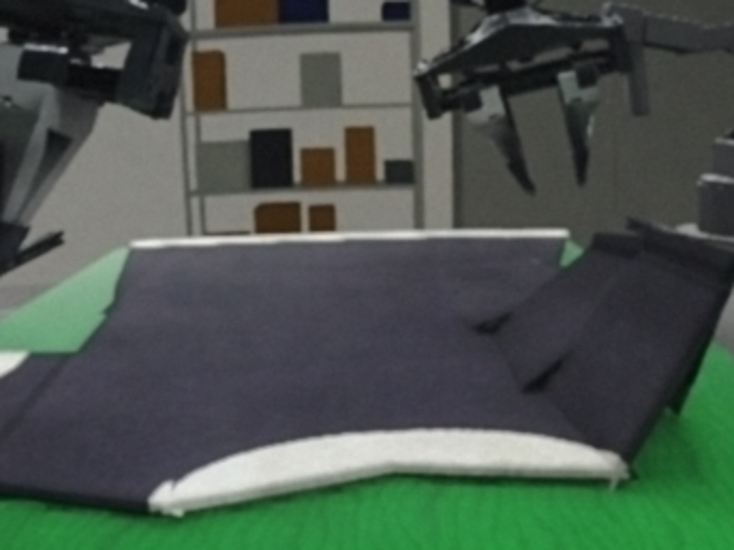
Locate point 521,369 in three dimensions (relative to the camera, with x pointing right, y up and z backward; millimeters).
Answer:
(56, -34, -296)

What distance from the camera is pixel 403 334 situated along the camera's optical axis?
36.0cm

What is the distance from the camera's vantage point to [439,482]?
226 mm

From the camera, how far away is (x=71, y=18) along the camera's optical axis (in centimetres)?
29.3

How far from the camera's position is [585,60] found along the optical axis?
552 millimetres

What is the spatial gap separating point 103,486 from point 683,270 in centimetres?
19.1

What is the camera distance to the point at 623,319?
0.268 m

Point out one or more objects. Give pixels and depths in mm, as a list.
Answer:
- garment [574, 379]: 269 mm

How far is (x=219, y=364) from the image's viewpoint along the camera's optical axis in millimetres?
323

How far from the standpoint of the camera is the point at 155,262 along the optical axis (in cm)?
55.8

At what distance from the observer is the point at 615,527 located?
0.196 meters

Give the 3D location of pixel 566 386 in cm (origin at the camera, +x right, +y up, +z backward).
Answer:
(6.7, -3.7, -27.1)

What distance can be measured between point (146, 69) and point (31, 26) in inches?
2.62
